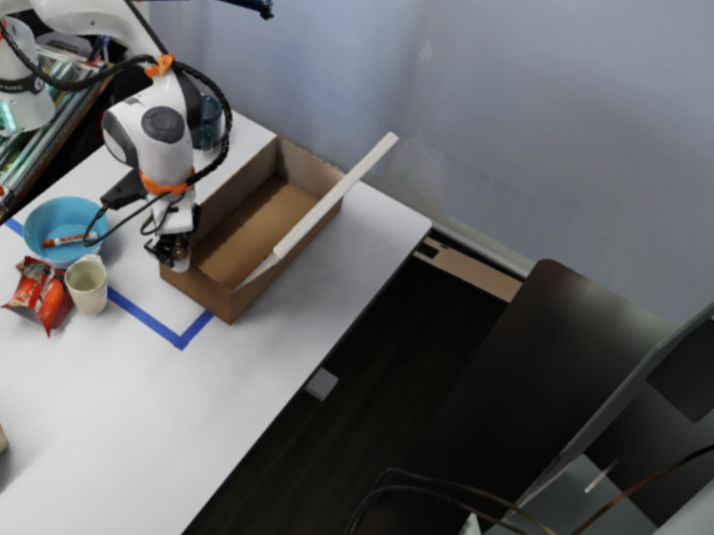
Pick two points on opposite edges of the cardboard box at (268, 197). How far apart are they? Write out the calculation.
True size ≈ 22.4 cm
Opposite edges: (239, 169), (312, 239)
Apparent size = sqrt((312 - 239)^2 + (239 - 169)^2) = 101 px
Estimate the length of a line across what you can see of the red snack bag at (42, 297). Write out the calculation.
True size ≈ 11.9 cm
Opposite edges: (17, 283), (70, 312)
Apparent size = sqrt((70 - 17)^2 + (312 - 283)^2) = 60 px
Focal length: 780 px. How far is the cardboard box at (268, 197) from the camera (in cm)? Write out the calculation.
Depth = focal length * true size / apparent size = 780 * 22.4 / 101 = 173.0 cm
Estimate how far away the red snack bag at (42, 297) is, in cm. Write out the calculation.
Depth = focal length * true size / apparent size = 780 * 11.9 / 60 = 154.7 cm
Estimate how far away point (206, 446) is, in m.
1.46
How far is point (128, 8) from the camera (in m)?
1.28
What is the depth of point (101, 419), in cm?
148.4
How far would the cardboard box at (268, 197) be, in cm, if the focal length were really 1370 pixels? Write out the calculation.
Depth = focal length * true size / apparent size = 1370 * 22.4 / 101 = 303.8 cm
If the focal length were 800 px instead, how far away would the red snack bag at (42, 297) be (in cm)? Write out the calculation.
Depth = focal length * true size / apparent size = 800 * 11.9 / 60 = 158.7 cm
